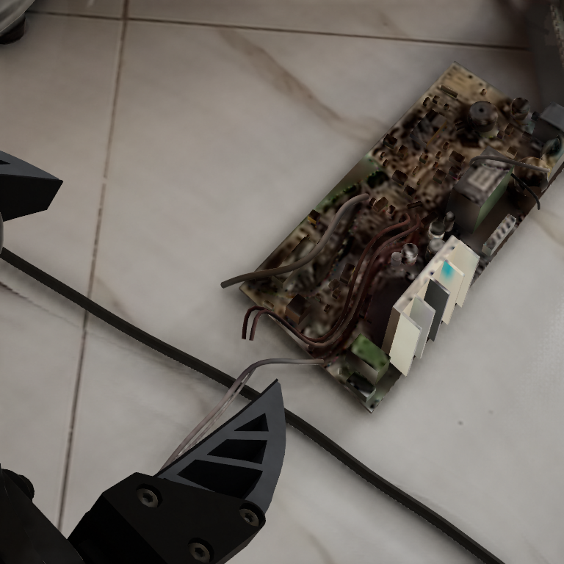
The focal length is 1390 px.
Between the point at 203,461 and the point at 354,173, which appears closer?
the point at 203,461

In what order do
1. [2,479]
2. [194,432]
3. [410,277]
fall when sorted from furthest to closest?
[410,277] > [194,432] > [2,479]

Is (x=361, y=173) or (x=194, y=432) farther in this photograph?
(x=361, y=173)

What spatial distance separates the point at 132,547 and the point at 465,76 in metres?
0.42

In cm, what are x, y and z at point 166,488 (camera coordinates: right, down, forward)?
(-2.4, 4.2, 28.5)

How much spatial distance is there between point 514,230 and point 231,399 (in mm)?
155

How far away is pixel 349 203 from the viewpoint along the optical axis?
1.955 feet

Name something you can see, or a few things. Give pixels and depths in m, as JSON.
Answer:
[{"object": "black cord", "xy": [454, 529], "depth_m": 0.539}, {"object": "circuit board", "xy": [373, 251], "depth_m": 0.600}]

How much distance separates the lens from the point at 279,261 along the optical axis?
1.940ft

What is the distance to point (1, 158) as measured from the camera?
0.36 meters

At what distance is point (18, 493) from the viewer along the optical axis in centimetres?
27.5

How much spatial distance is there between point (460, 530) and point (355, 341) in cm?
8.7

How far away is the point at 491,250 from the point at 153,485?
343 mm

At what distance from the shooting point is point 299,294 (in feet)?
1.92

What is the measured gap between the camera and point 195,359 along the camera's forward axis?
0.57m

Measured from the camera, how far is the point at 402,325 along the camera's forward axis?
1.793 ft

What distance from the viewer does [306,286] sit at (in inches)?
23.09

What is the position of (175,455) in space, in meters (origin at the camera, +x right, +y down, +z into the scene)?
(-0.041, 0.068, 0.542)
